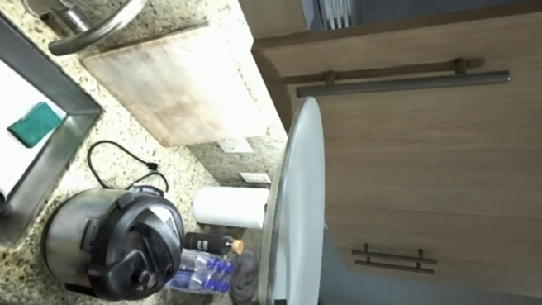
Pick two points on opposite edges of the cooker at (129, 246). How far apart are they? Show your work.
Physical size ≈ 17.8 cm
Opposite edges: (97, 237), (180, 262)
Apparent size = sqrt((180 - 97)^2 + (262 - 237)^2) = 87 px
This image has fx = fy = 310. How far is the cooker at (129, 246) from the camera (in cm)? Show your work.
Distance = focal length * physical size / apparent size = 310 * 17.8 / 87 = 63.4 cm
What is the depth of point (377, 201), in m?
0.60
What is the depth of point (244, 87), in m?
0.81
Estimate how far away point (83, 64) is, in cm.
79.0
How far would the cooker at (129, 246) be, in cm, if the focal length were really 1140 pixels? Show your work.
Distance = focal length * physical size / apparent size = 1140 * 17.8 / 87 = 233.2 cm
